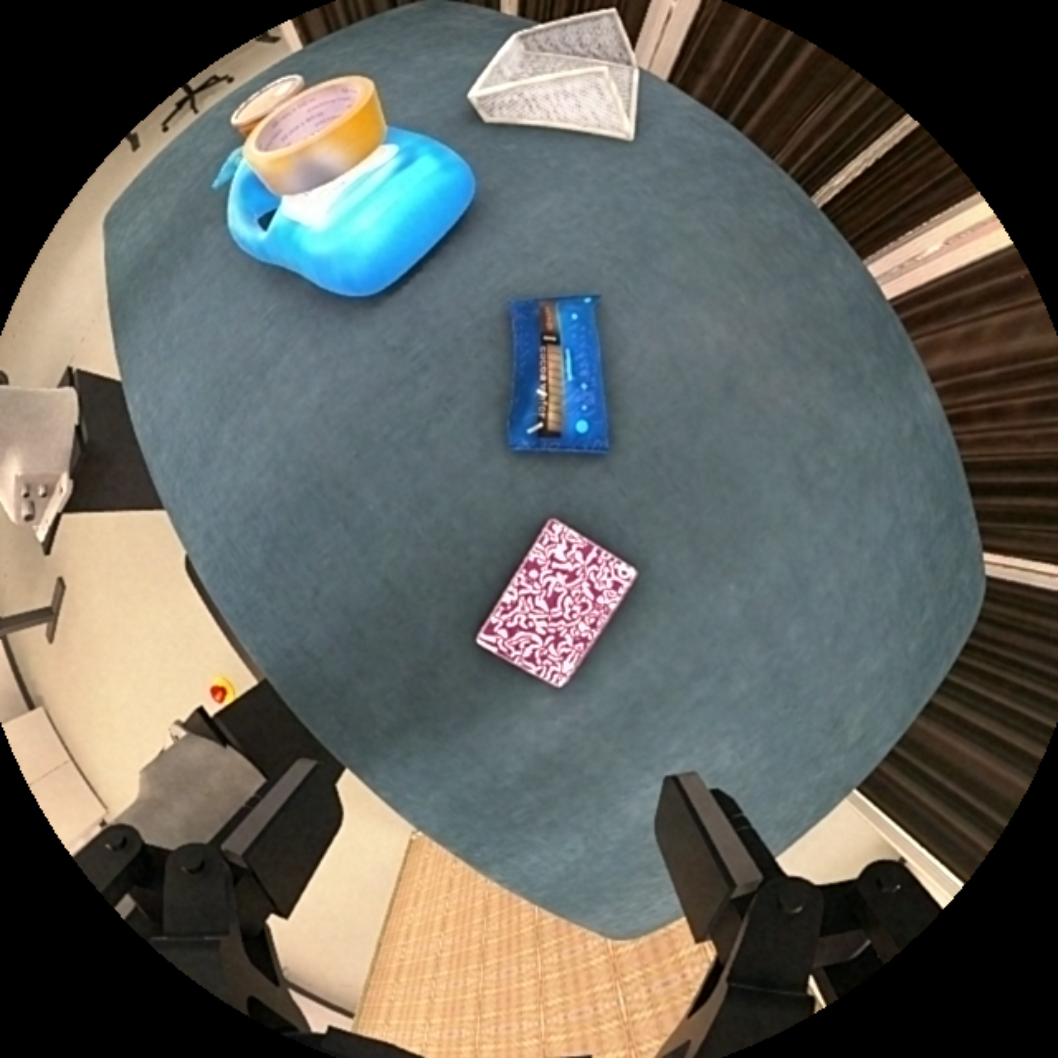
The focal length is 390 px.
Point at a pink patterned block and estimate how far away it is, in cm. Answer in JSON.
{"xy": [584, 597], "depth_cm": 23.2}
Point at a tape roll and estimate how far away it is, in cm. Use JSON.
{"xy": [352, 142], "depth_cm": 13.6}
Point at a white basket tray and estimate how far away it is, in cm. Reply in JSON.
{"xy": [554, 96], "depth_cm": 18.8}
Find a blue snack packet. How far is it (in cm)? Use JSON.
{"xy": [559, 371], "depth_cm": 22.2}
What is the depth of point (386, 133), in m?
0.154
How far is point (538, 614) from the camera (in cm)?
23.2
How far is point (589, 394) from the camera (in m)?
0.225
